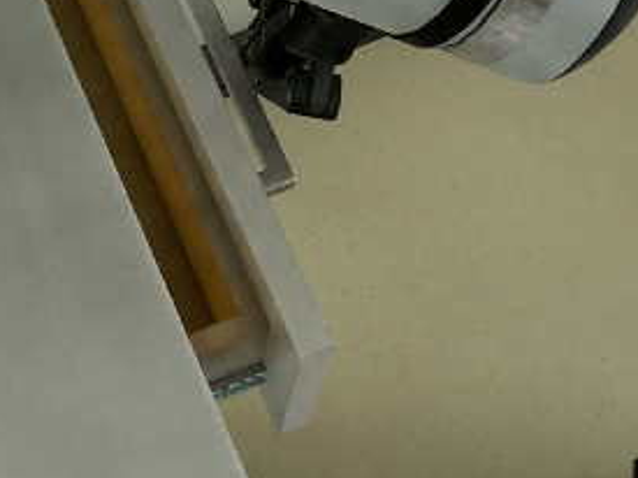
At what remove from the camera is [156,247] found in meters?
0.91

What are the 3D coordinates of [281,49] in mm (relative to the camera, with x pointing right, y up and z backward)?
(-20, 100, -875)

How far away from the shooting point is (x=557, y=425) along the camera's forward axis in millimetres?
1627

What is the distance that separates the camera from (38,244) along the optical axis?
736 millimetres

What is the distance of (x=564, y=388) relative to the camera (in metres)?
1.64

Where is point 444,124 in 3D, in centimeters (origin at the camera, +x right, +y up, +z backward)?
(13.1, 12.0, -172.7)

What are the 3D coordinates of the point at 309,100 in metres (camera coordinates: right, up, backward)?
(-0.005, 0.070, -0.838)

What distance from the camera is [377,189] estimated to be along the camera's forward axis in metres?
1.70

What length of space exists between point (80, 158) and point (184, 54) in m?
0.10

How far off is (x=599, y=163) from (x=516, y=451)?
32.3 centimetres

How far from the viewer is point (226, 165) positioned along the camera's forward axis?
800 millimetres

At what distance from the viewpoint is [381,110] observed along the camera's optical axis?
1.73 m

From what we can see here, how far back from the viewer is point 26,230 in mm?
738

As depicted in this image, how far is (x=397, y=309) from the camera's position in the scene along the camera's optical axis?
5.424 feet
